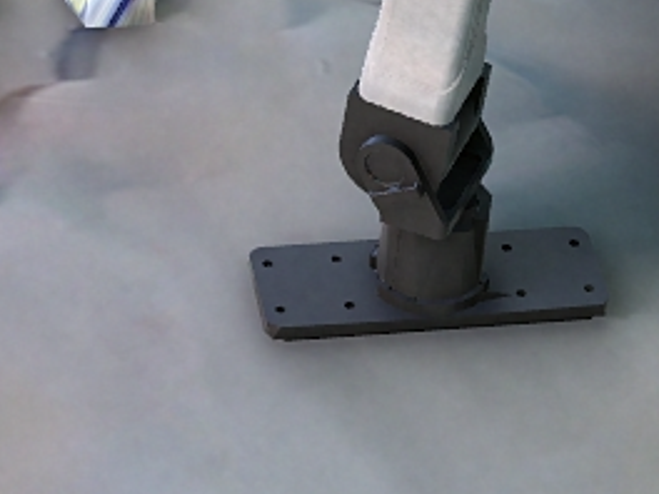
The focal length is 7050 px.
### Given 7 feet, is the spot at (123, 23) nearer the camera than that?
No

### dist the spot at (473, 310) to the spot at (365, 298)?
0.2 feet

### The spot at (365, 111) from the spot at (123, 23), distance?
1.0 feet

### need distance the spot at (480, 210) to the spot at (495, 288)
0.2 feet

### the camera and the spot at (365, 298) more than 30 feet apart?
No

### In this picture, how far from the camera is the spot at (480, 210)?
13.1 feet

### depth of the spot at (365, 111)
12.9 feet

